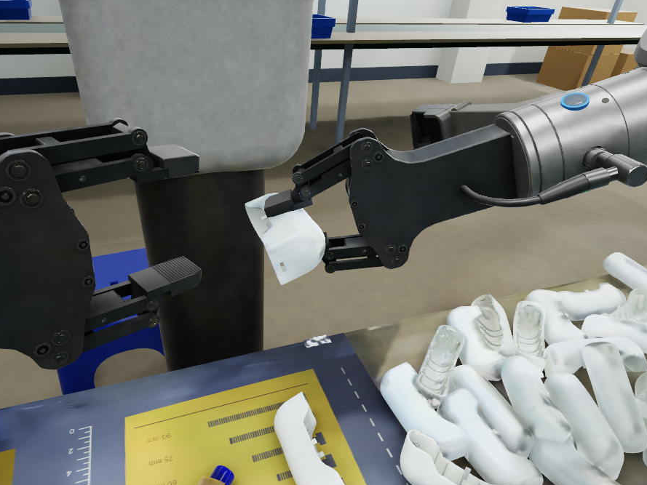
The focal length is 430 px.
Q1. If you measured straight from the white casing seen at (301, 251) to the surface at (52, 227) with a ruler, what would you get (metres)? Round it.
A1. 0.13 meters or so.

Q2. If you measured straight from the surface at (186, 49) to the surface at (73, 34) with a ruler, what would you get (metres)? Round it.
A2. 0.07 meters or so.

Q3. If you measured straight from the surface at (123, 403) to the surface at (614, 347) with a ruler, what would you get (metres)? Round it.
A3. 0.46 meters or so.

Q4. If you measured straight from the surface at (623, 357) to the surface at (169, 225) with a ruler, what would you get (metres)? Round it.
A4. 0.47 meters or so.

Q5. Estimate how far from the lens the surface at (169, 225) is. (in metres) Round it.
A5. About 0.39 meters.

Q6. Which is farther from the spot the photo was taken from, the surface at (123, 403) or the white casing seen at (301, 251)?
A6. The surface at (123, 403) is the more distant one.

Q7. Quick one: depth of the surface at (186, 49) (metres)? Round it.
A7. Maybe 0.29 meters.

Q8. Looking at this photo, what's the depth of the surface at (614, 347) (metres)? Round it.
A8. It's roughly 0.42 meters from the lens.

